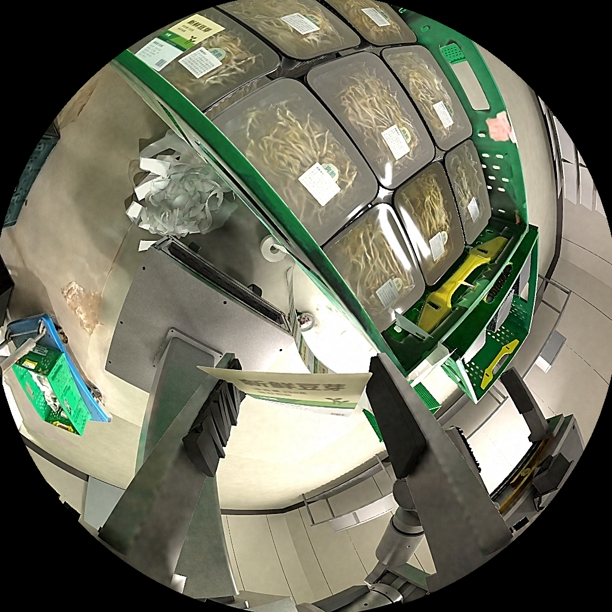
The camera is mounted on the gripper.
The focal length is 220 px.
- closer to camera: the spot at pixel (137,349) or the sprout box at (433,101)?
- The sprout box at (433,101).
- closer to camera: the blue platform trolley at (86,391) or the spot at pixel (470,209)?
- The spot at pixel (470,209).
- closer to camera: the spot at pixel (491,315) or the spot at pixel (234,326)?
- The spot at pixel (491,315).
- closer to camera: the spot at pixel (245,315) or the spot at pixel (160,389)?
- The spot at pixel (160,389).
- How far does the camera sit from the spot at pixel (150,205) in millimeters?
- 606 mm.
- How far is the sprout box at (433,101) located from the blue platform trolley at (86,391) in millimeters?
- 1877 mm.
